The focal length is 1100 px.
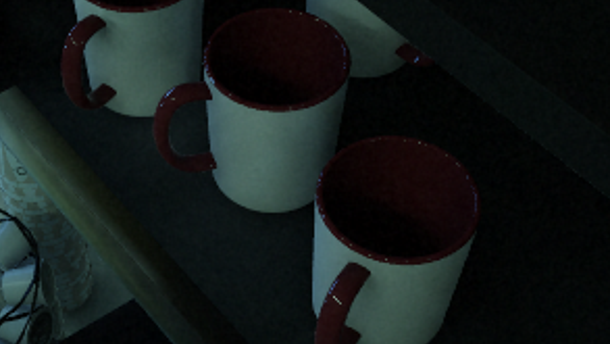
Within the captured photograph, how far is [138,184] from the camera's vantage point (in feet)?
2.206

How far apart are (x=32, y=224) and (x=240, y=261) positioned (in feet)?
2.110

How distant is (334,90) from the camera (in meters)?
0.597

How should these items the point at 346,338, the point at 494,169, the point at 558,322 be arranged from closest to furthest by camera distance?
1. the point at 346,338
2. the point at 558,322
3. the point at 494,169

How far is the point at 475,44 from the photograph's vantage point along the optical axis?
1.002 feet

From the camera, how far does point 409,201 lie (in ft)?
1.998

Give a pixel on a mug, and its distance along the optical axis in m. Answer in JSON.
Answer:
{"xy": [261, 167], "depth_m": 0.626}

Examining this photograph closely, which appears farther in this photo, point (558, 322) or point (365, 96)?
point (365, 96)

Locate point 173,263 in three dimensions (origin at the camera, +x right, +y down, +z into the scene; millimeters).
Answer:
(-76, 53, 636)

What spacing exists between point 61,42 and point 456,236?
0.304 m

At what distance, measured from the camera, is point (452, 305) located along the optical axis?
0.629m

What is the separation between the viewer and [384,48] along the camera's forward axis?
2.360ft

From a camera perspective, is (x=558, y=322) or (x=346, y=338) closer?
(x=346, y=338)

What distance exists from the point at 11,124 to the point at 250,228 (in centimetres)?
17.9

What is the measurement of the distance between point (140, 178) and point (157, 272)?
0.072 meters

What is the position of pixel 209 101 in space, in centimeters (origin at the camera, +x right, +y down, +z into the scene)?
(-5.4, -4.0, 61.8)

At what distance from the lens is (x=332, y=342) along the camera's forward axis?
53.6 centimetres

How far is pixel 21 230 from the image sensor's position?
3.698 feet
